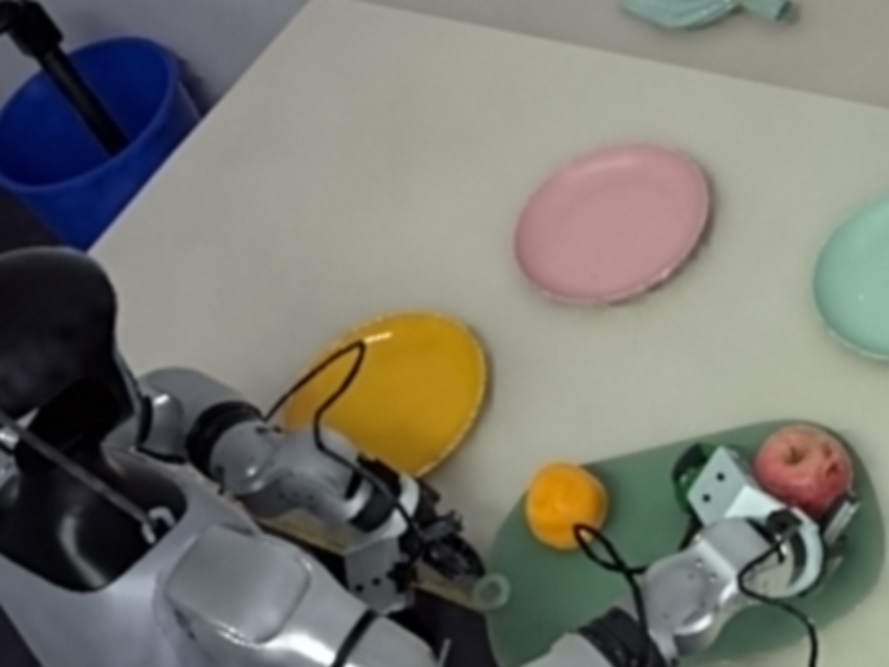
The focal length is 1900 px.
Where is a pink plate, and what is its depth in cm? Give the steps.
Location: (591, 234)
Edge pixels: (519, 269), (702, 177)
Size in pixels = sqrt((702 - 519)^2 + (269 - 177)^2) = 205 px
Actual size ≈ 18.9 cm
Distance from the camera = focal length * actual size / size in pixels = 1900 * 18.9 / 205 = 175.2 cm
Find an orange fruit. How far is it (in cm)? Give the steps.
Location: (548, 501)
Edge pixels: (547, 542), (583, 469)
Size in pixels = sqrt((583 - 547)^2 + (542 - 469)^2) = 81 px
Actual size ≈ 6.3 cm
Distance from the camera = focal length * actual size / size in pixels = 1900 * 6.3 / 81 = 147.8 cm
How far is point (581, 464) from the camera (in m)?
1.589
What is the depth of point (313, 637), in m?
1.209
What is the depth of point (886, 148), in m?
1.739
